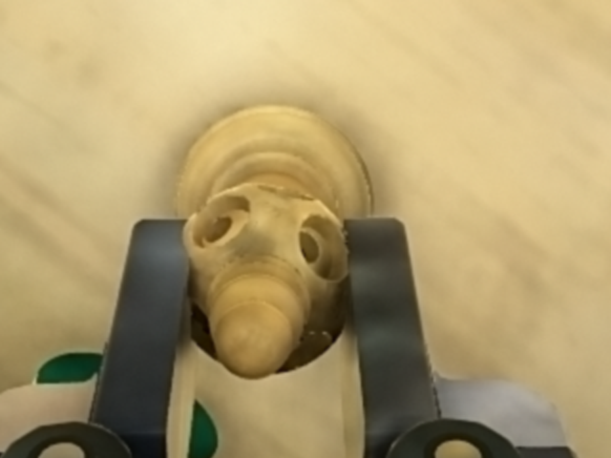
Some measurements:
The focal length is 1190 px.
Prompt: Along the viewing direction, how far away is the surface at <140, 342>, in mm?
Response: About 117 millimeters.

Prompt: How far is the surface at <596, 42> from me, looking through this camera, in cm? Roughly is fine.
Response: About 18 centimeters.

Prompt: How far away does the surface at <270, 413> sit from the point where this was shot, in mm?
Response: About 189 millimeters.

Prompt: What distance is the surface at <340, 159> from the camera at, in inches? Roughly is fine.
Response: About 7 inches.

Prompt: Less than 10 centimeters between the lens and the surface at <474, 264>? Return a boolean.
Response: False

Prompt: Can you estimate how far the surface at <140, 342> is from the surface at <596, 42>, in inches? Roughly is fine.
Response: About 4 inches.

